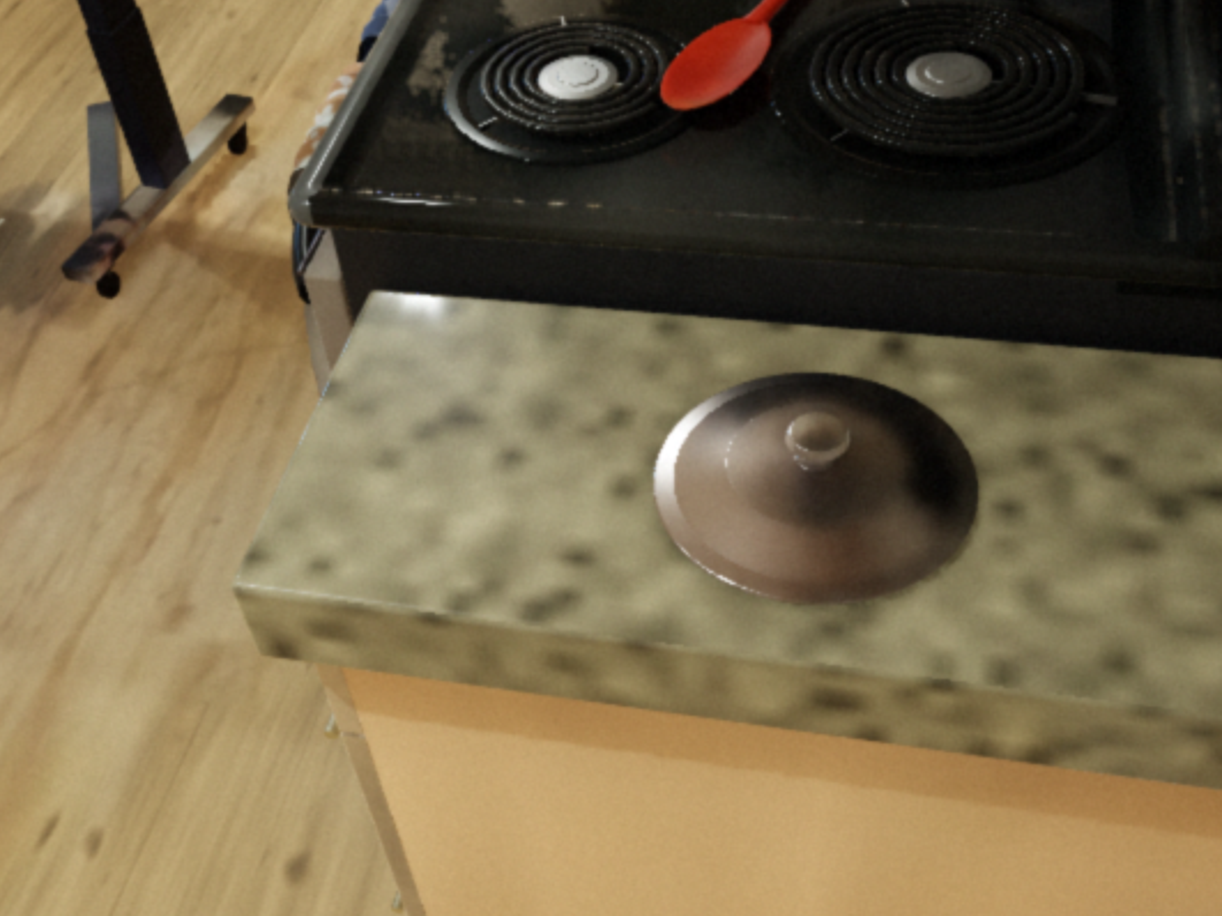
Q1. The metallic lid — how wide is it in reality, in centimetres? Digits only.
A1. 18.1

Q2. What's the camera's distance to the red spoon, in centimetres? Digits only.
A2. 92.2

